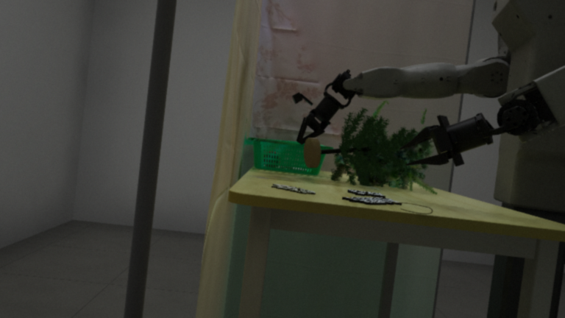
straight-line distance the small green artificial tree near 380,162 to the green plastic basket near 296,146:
265 millimeters.
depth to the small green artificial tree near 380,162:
1187 millimeters.
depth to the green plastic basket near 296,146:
1319 millimeters.
